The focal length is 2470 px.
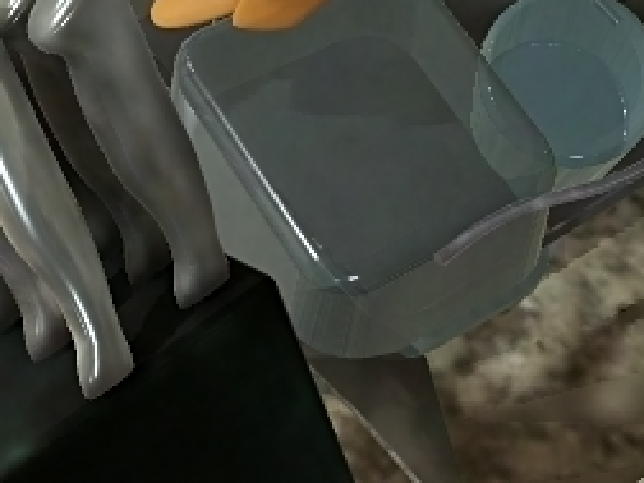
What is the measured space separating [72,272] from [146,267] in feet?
0.20

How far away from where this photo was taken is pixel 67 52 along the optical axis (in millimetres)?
770

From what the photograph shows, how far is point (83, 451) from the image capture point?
80.3 centimetres

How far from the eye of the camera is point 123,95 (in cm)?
78.2

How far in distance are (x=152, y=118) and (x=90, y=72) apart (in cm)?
2.7

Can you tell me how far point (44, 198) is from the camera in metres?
0.78

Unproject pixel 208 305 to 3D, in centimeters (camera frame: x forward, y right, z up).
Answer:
(82.8, -3.8, -2.1)

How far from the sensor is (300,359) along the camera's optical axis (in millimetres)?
846

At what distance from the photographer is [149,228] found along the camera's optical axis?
843 mm

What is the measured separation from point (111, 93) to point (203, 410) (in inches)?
4.58

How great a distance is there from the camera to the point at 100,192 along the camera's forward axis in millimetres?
831

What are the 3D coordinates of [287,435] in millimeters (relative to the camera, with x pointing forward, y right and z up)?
(852, -12, -67)

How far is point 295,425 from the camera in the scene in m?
0.85

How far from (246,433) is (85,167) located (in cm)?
10.6

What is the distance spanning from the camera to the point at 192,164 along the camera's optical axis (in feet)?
2.65

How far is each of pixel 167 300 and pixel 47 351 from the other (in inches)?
1.72

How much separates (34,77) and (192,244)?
2.96 inches

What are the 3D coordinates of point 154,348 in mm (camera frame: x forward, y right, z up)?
(816, -55, -35)
